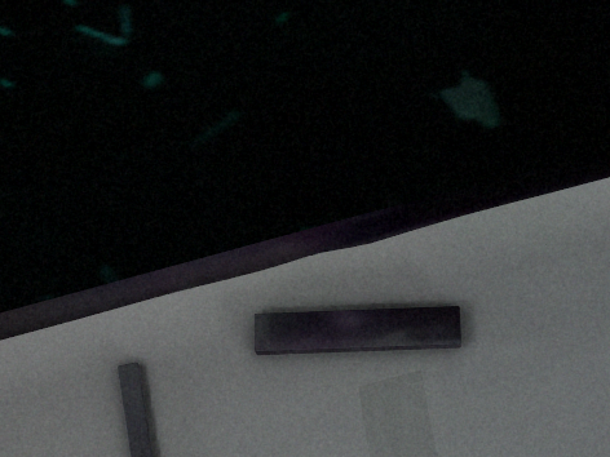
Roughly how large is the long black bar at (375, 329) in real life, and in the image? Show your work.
Actual size: about 28.3 cm
Endpoints: (254, 334), (461, 326)
Apparent size = sqrt((461 - 254)^2 + (334 - 326)^2) = 207 px
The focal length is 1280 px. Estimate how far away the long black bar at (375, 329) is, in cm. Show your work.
Distance from the camera = focal length * actual size / apparent size = 1280 * 28.3 / 207 = 175.0 cm
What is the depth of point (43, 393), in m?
1.789
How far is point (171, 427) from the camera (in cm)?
176.3
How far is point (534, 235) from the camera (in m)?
1.802
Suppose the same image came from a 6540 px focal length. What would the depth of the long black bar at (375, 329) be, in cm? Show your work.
Distance from the camera = focal length * actual size / apparent size = 6540 * 28.3 / 207 = 894.1 cm
